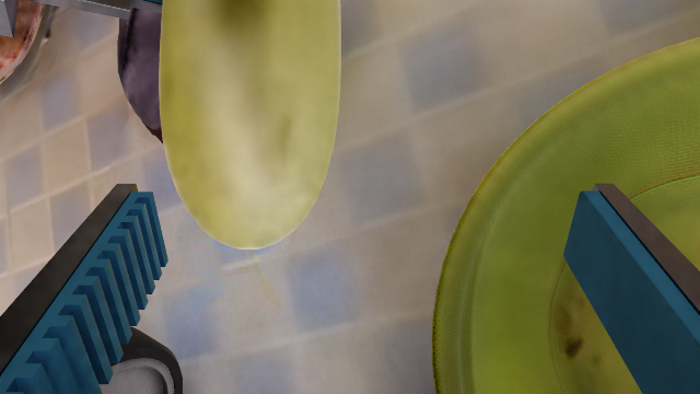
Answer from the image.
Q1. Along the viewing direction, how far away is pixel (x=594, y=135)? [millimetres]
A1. About 270 millimeters

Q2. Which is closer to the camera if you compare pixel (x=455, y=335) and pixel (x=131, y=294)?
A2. Pixel (x=131, y=294)

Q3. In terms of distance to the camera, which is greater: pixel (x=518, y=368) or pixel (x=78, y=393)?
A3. Pixel (x=518, y=368)

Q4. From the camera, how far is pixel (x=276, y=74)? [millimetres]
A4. About 134 millimeters

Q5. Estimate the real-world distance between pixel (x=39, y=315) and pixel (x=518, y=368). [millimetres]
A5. About 294 millimeters

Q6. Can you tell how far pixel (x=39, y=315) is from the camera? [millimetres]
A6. About 67 millimeters

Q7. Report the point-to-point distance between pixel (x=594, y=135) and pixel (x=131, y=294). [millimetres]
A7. About 252 millimeters

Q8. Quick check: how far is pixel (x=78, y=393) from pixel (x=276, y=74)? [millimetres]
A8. About 88 millimeters

